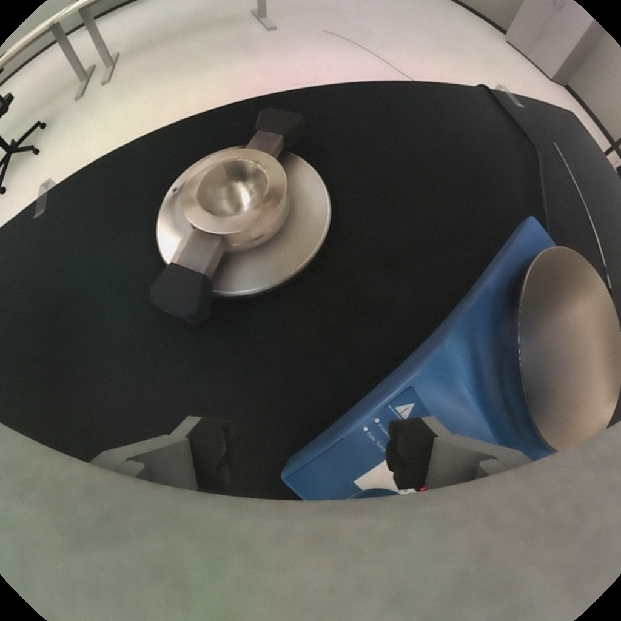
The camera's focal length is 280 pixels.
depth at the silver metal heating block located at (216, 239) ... 0.172 meters
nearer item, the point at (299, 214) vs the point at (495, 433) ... the point at (495, 433)
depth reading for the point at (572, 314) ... 0.122 meters
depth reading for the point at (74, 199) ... 0.215 meters
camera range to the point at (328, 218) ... 0.205 meters
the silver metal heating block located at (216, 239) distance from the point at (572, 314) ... 0.236 meters
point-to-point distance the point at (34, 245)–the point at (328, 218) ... 0.327 meters
